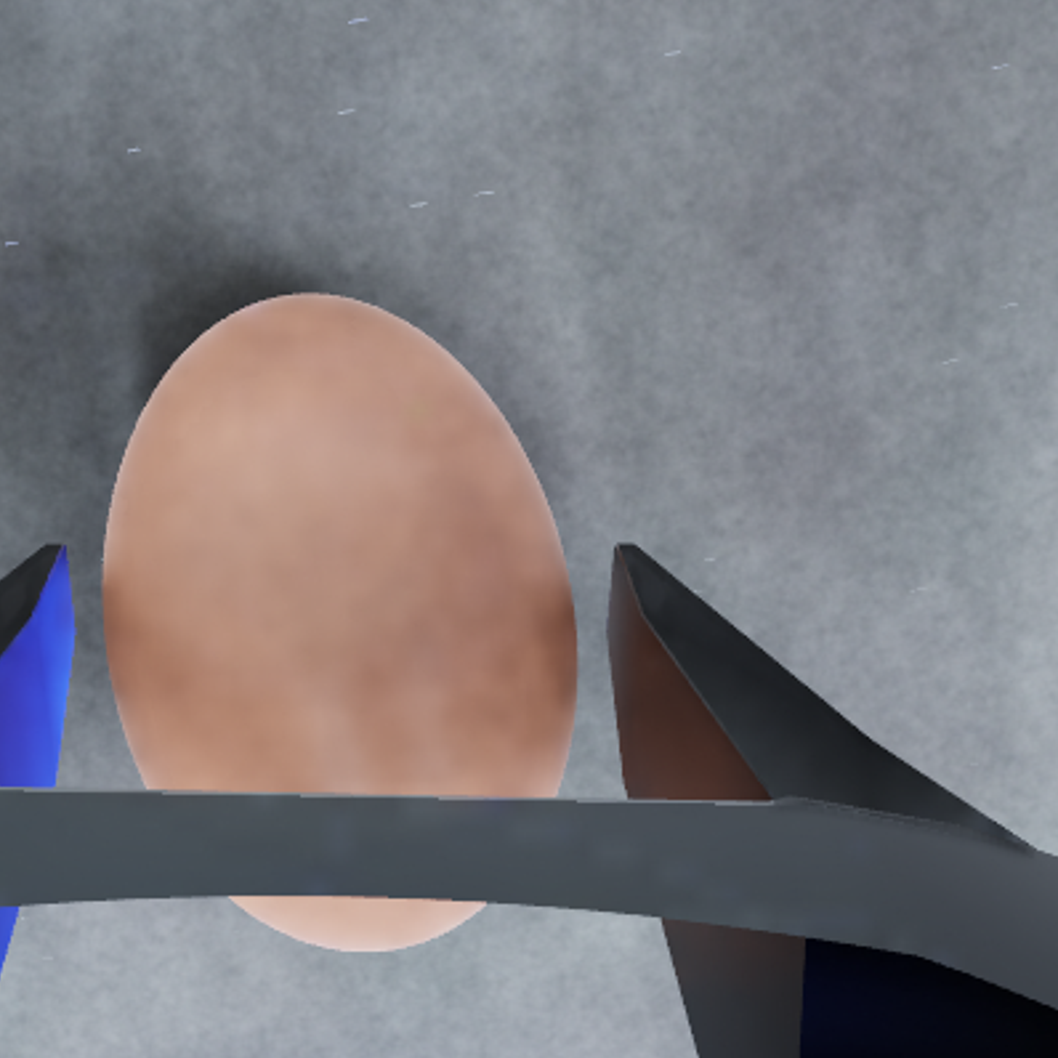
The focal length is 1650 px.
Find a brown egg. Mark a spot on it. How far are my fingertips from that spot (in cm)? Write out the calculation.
Where the fingertips would meet: at (340, 599), depth: about 15.6 cm
Brown egg: at (360, 474), depth: about 13.4 cm
Forward = object depth - fingertip depth = 13.4 - 15.6 = -2.2 cm
Right of the fingertips: about 0.2 cm
Down from the fingertips: about -1.2 cm
Distance = sqrt(forward^2 + right^2 + down^2) = sqrt((-2.2)^2 + 0.2^2 + (-1.2)^2) = 2.5 cm
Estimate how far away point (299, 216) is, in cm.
16.9
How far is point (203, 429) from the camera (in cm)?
13.8
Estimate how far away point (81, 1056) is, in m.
0.184
